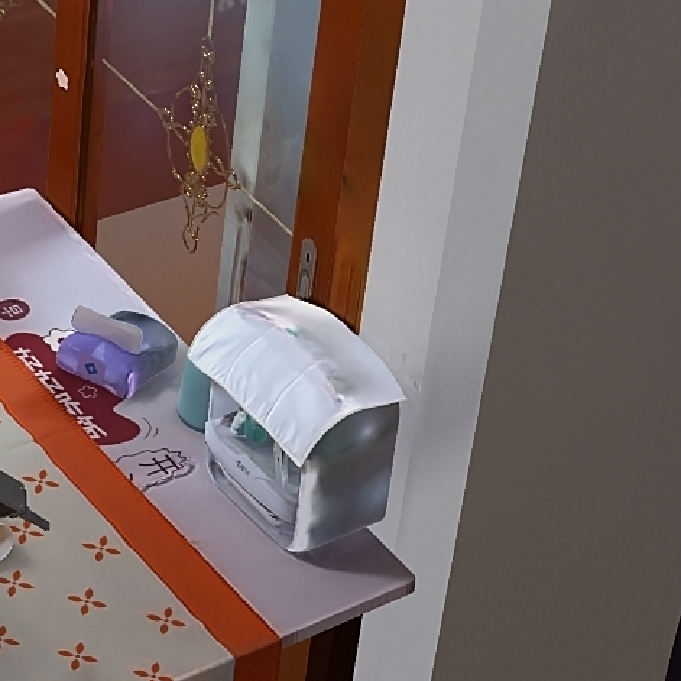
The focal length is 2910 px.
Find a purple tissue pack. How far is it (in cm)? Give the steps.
Pixel: (140, 349)
Edge pixels: (72, 325), (163, 371)
Apparent span = √((163 − 72)² + (371 − 325)²) = 102 px
Physical span ≈ 16.6 cm
Distance = focal length × physical span / apparent span = 2910 × 16.6 / 102 = 473.6 cm
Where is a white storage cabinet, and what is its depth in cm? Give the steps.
Pixel: (330, 411)
Edge pixels: (282, 294), (325, 543)
Apparent span = √((325 − 282)² + (543 − 294)²) = 253 px
Physical span ≈ 39.2 cm
Distance = focal length × physical span / apparent span = 2910 × 39.2 / 253 = 450.9 cm
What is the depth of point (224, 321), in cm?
443.1
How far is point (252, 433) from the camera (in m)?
4.457
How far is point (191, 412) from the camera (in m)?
4.640
